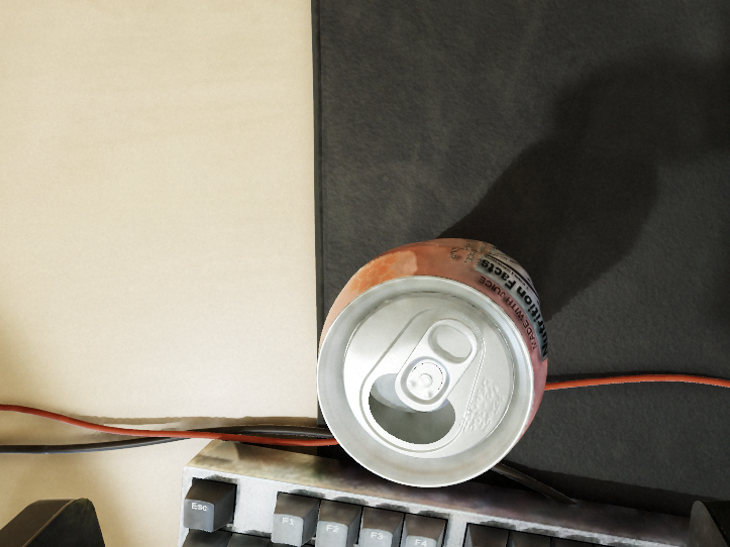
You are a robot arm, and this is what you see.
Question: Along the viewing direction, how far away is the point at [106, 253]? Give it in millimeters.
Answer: 277 millimeters.

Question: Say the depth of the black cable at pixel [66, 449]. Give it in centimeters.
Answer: 28.2 centimeters.

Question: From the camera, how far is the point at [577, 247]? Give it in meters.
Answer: 0.223 meters.

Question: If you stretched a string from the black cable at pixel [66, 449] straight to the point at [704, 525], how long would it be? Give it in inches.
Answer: 11.5 inches.

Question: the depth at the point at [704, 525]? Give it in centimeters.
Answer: 6.1 centimeters.

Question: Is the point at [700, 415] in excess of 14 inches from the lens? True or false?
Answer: False.

